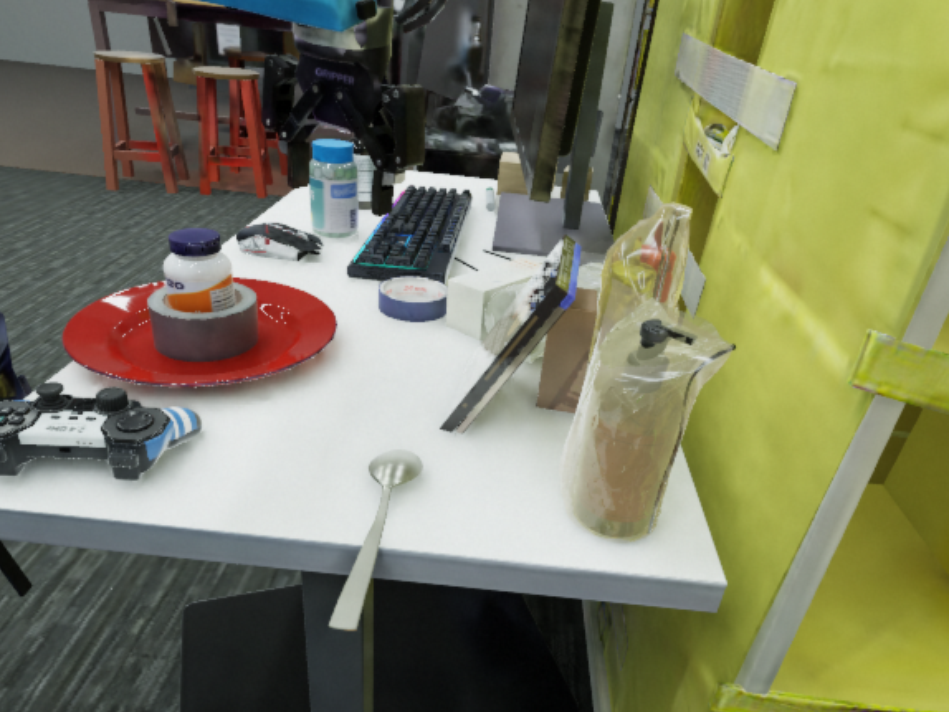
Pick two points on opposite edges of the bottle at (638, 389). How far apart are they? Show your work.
Real size ≈ 17.7 cm
Edge pixels: (578, 527), (675, 308)
Size in the image = sqrt((675 - 578)^2 + (527 - 308)^2) = 240 px
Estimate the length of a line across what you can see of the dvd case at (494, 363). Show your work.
Real size ≈ 20.1 cm
Edge pixels: (443, 429), (580, 253)
Size in the image = sqrt((580 - 443)^2 + (429 - 253)^2) = 223 px
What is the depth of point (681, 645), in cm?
66.0
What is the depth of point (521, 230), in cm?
115.8
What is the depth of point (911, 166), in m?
0.374
